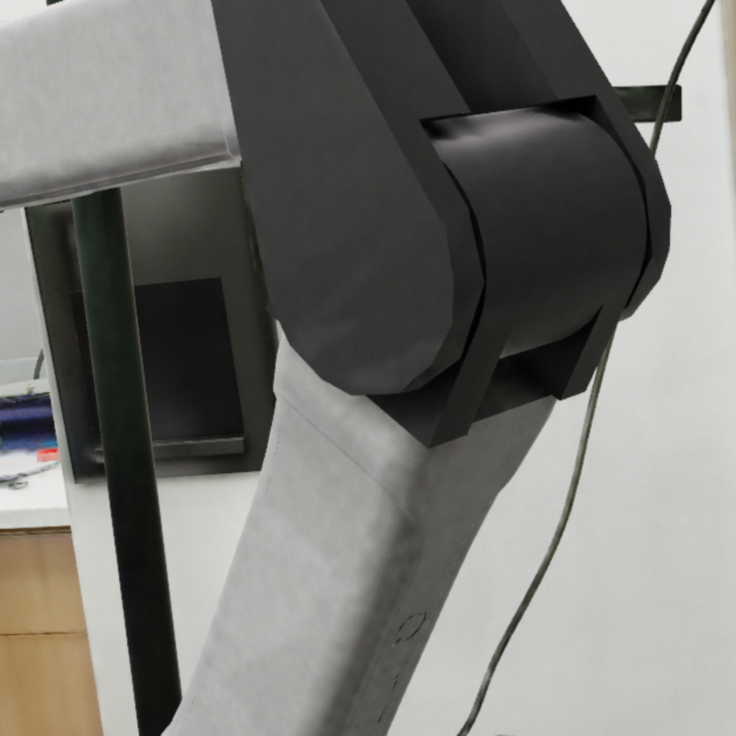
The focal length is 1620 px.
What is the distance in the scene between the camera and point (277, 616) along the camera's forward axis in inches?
18.26

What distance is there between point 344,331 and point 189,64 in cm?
9.4

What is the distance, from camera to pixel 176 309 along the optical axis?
191.7cm

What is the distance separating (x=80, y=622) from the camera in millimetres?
2212

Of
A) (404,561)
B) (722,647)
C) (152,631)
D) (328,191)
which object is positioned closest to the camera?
(328,191)

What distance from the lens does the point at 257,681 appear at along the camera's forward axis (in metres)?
0.476

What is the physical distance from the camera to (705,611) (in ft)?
5.949

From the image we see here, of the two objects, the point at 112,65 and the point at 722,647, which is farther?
the point at 722,647

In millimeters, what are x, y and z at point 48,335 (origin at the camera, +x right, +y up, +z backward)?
(-383, 39, -1972)

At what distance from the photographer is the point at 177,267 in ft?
6.258

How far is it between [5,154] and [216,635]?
0.160 m

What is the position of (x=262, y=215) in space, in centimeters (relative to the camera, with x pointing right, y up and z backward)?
(-2.6, 3.7, -40.2)

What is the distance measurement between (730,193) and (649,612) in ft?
1.585

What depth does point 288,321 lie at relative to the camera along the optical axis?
1.324 ft

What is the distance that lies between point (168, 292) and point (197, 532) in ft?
0.972

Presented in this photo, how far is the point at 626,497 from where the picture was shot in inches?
71.44

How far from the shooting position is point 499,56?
1.384ft

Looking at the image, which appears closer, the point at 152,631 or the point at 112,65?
the point at 112,65

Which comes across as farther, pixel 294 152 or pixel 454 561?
pixel 454 561

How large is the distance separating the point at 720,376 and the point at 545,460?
8.66 inches

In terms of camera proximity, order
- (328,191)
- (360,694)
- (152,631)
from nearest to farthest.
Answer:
(328,191), (360,694), (152,631)

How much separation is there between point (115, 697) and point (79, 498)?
10.28 inches

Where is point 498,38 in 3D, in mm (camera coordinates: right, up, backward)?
(34, 85, -421)
